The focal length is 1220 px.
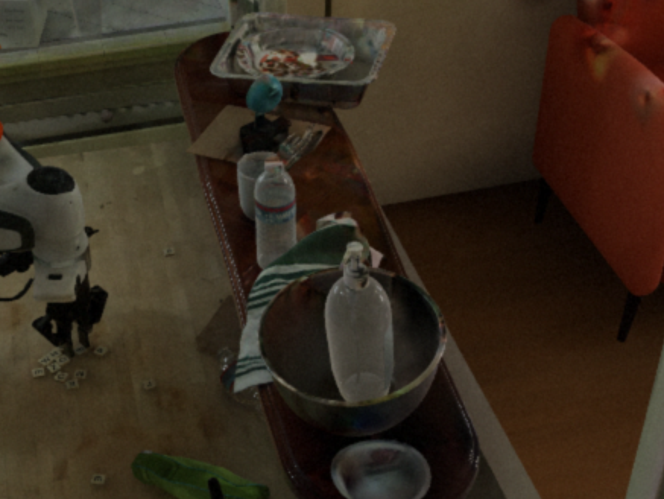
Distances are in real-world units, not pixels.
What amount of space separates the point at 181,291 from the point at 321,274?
0.492m

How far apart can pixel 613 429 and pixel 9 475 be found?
1816 millimetres

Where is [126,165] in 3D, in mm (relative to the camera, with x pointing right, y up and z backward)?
(-416, 171, -2452)

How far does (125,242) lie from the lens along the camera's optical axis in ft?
7.413

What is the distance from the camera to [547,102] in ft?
11.656

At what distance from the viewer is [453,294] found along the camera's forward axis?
3578 millimetres

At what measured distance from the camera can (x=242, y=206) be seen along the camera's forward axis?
2039mm

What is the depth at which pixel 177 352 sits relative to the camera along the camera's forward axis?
2037 millimetres

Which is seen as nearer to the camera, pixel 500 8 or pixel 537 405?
pixel 537 405

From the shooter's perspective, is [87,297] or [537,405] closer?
[87,297]

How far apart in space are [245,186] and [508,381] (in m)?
1.516

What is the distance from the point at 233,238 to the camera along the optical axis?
2.026 m

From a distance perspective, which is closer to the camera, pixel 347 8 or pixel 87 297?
pixel 87 297

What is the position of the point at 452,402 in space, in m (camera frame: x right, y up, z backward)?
(0.170, -0.216, -1.745)

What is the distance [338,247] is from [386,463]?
1.169ft

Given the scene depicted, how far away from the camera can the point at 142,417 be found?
6.306 feet

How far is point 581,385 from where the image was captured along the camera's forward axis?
3.300 meters

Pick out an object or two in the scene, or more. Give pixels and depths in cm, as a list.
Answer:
- shallow dish [379,476]: 163.4 cm
- green pouch [192,479]: 182.6 cm
- clear bottle [368,311]: 160.2 cm
